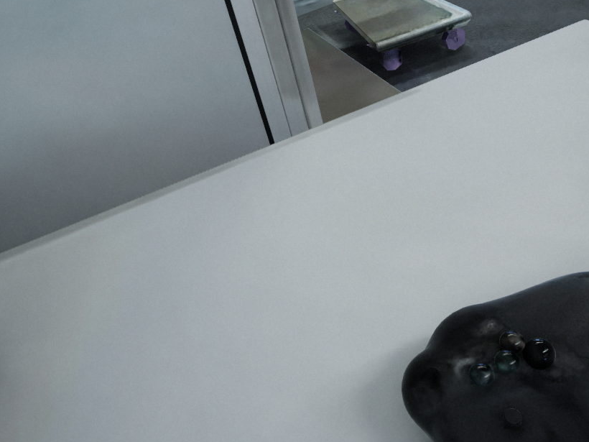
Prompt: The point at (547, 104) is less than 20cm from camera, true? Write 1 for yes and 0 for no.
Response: 0

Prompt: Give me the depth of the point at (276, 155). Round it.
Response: 46cm

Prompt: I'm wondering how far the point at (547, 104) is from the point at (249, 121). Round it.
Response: 25cm

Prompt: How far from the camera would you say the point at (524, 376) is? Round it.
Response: 20cm

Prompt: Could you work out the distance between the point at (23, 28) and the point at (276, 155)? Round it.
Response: 21cm

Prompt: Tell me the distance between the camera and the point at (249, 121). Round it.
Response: 54cm

